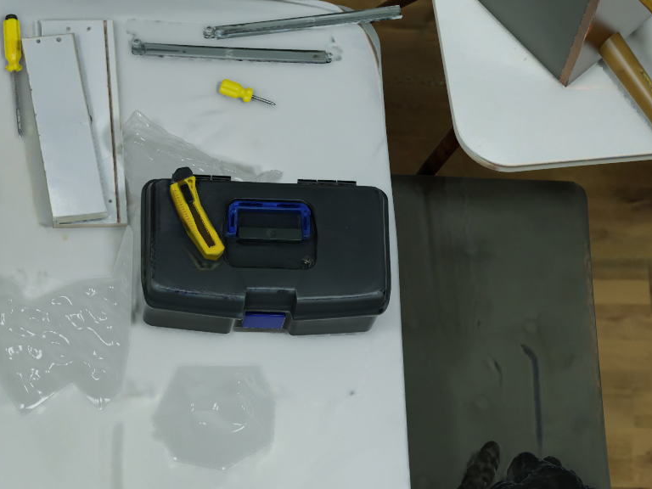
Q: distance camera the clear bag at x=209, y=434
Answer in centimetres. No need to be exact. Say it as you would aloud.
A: Four hundred forty-three centimetres
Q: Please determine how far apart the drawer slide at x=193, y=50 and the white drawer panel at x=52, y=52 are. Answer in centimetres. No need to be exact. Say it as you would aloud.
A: Twenty-three centimetres
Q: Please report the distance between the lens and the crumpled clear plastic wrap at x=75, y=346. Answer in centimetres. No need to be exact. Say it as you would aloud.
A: Four hundred forty-eight centimetres
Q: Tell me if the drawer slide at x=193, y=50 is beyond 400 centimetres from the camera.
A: Yes
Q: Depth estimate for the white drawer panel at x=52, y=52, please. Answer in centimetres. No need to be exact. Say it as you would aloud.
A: Four hundred sixty-four centimetres
